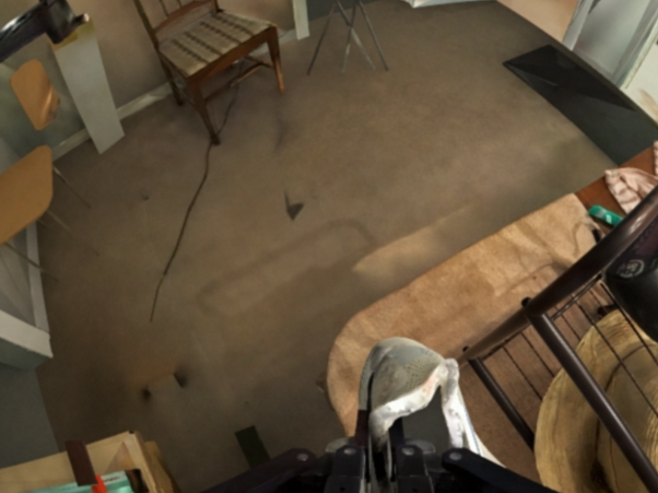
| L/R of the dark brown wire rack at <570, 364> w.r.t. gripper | right |
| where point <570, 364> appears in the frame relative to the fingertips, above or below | above |
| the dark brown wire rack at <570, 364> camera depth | 218 mm |
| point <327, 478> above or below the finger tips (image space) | below |
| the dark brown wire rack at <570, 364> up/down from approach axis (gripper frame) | 7 mm up |
